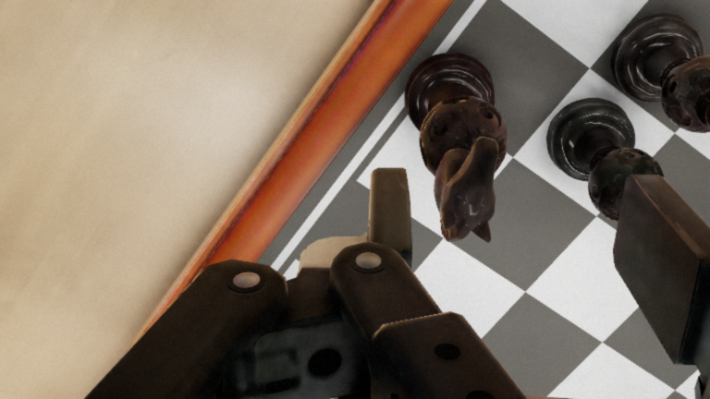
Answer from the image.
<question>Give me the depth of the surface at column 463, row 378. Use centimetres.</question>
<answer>I'd estimate 8.7 cm.</answer>
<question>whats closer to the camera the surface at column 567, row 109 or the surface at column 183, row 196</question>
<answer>That's the surface at column 567, row 109.</answer>
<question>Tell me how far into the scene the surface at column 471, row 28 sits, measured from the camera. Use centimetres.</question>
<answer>Looks like 25.5 cm.</answer>
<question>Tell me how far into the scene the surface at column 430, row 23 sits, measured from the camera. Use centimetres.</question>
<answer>The camera is 25.5 cm from the surface at column 430, row 23.</answer>
